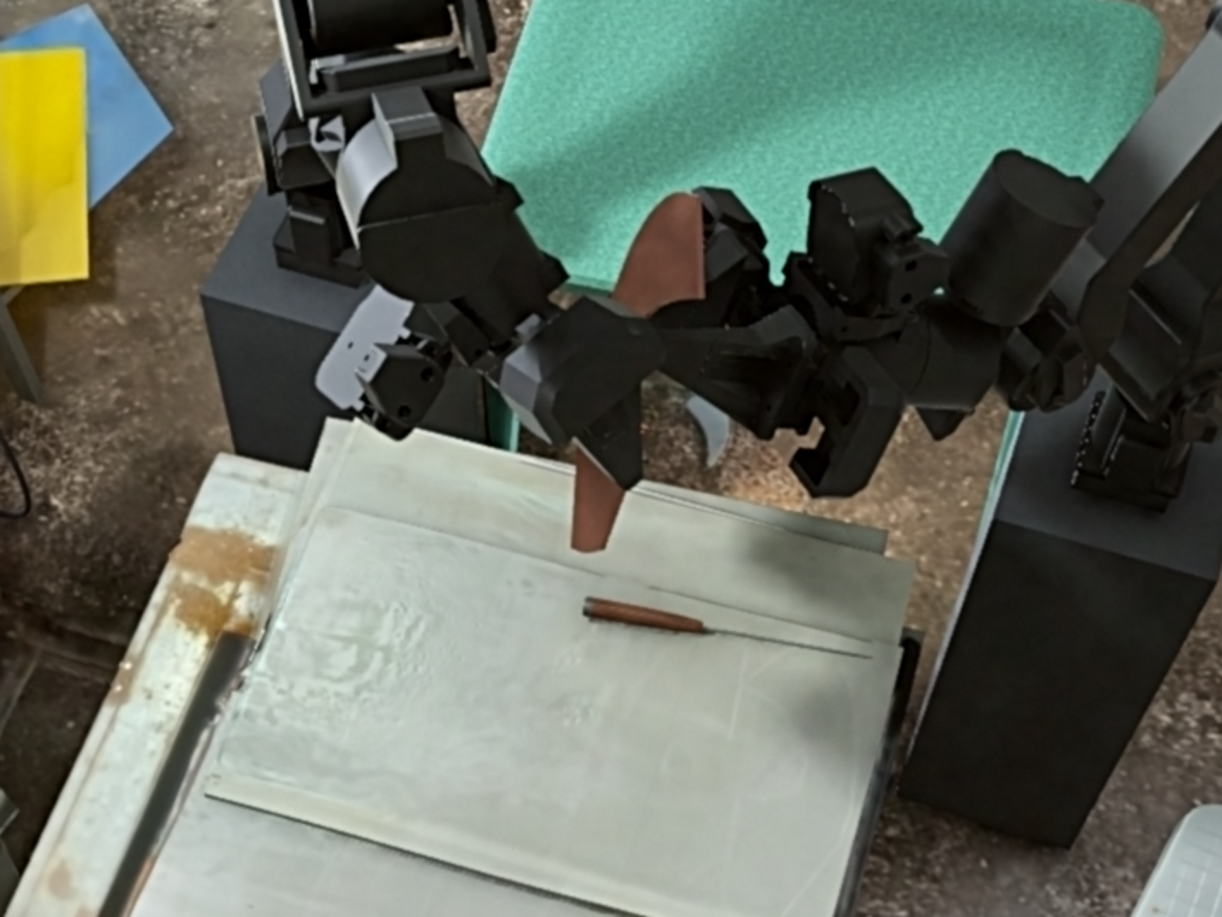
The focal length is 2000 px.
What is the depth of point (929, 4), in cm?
153.7
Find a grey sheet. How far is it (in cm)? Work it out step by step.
Location: (757, 809)
Edge pixels: (262, 656), (863, 806)
Span in the image = √((863 − 262)² + (806 − 656)²) = 619 px
True span ≈ 35.1 cm
Depth = focal length × true span / span in the image = 2000 × 35.1 / 619 = 113.4 cm
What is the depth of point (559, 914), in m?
1.076
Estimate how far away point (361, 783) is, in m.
1.110
